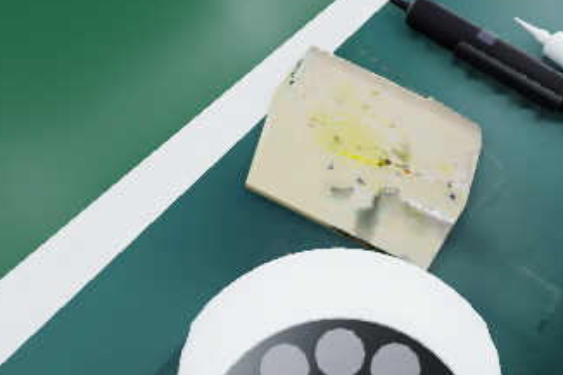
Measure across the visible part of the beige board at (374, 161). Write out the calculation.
Actual size ≈ 17.0 cm
Edges: (267, 114), (465, 202)
Size in the image = √((465 − 267)² + (202 − 114)²) = 217 px
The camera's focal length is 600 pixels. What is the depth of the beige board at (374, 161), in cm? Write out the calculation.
Distance from the camera = focal length × actual size / size in the image = 600 × 17.0 / 217 = 47.0 cm
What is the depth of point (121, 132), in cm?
43.9
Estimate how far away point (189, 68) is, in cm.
49.9
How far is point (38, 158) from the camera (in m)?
0.41
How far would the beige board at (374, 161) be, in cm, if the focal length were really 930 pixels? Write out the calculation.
Distance from the camera = focal length × actual size / size in the image = 930 × 17.0 / 217 = 72.9 cm
